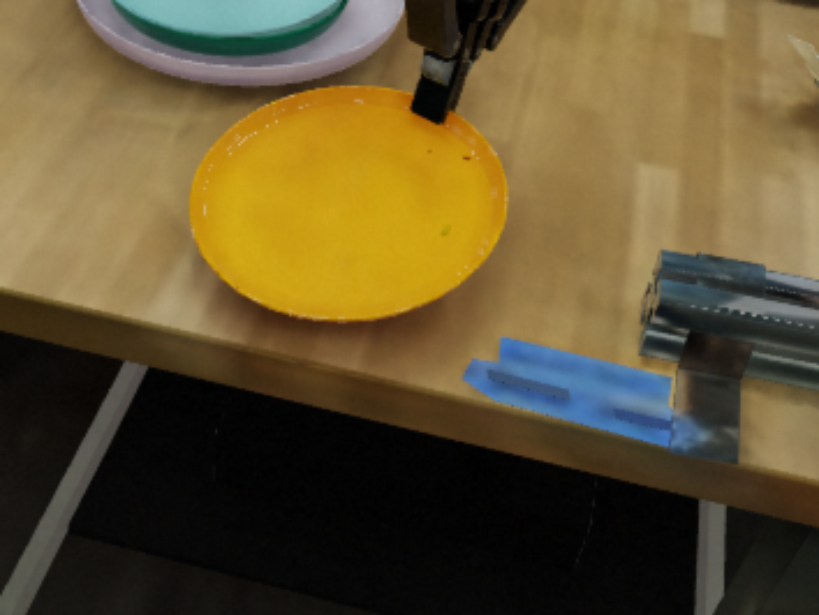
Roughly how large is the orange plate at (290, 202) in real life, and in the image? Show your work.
Actual size ≈ 17.9 cm
Opposite edges: (189, 203), (508, 203)
Size in pixels = 508 - 189 = 319 px
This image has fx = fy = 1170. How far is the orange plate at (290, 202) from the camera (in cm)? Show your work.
Distance = focal length * actual size / size in pixels = 1170 * 17.9 / 319 = 65.7 cm
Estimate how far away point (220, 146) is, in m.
0.686
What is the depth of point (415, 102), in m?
0.690
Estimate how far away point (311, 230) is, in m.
0.650
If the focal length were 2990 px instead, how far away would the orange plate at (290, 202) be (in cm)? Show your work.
Distance = focal length * actual size / size in pixels = 2990 * 17.9 / 319 = 167.8 cm
